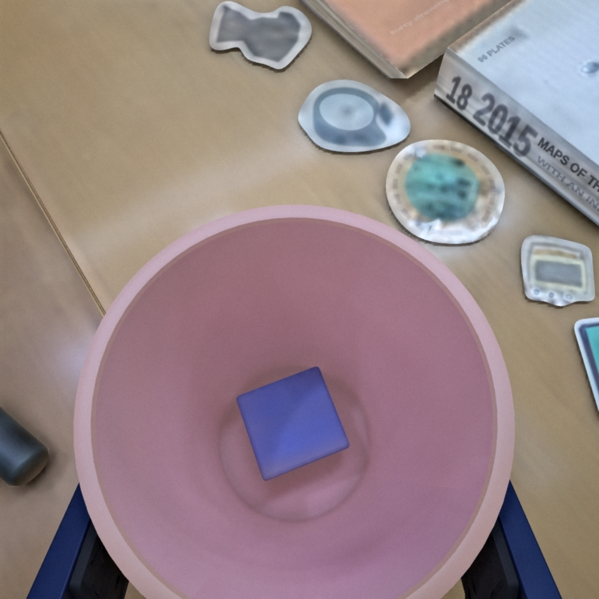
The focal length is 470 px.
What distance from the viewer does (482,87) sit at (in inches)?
9.39

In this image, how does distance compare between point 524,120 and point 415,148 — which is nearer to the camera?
point 524,120

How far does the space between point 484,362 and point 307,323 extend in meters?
0.067

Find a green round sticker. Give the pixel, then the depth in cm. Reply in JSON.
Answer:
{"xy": [464, 205], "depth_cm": 24.4}

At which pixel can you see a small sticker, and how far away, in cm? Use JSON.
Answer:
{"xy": [557, 258], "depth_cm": 23.4}

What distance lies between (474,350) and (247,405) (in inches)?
3.34

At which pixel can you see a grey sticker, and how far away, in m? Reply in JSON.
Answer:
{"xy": [271, 44], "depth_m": 0.280}

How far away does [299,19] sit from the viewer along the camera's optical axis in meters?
0.287

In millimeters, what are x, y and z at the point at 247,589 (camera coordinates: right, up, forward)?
(-10, -55, 89)

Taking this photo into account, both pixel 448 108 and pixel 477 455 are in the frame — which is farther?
pixel 448 108

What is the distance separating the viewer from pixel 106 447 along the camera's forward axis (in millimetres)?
87

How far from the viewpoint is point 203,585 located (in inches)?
3.27

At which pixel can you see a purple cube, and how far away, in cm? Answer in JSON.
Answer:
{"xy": [286, 419], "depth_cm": 15.3}

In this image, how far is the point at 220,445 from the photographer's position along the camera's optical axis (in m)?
0.176

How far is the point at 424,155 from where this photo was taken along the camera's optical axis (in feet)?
0.834

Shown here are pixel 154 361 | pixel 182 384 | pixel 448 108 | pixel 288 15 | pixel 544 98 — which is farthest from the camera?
pixel 288 15

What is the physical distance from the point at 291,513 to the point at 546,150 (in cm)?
20.5

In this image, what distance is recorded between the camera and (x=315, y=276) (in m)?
0.119

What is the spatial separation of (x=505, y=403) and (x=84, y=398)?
0.247 ft

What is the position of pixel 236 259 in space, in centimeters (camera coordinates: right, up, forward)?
(-1.4, 0.9, 10.7)

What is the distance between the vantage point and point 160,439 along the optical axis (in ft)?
0.381
